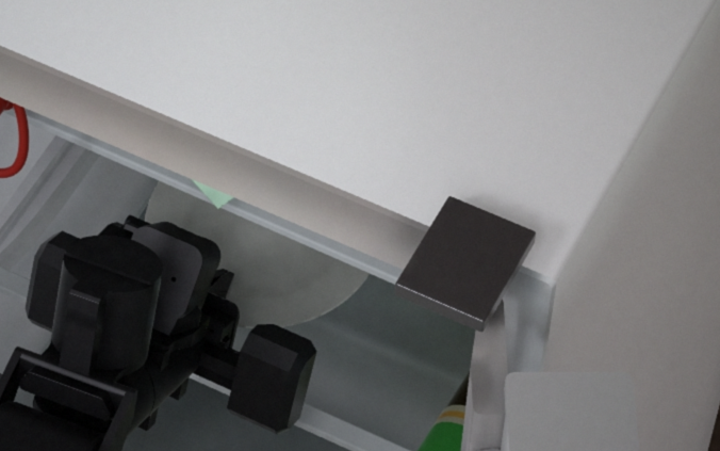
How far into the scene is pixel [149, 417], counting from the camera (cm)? 159.6 centimeters.
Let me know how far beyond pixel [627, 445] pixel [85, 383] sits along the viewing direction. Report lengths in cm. 38.3 centimeters.
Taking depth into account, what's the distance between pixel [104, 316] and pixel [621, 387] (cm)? 43.9 centimeters.
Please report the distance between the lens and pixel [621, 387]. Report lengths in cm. 113.9 centimeters.
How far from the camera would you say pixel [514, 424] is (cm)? 112.7 centimeters.
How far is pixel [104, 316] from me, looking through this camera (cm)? 149.5 centimeters.
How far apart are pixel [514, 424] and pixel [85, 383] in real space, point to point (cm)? 43.9 centimeters.
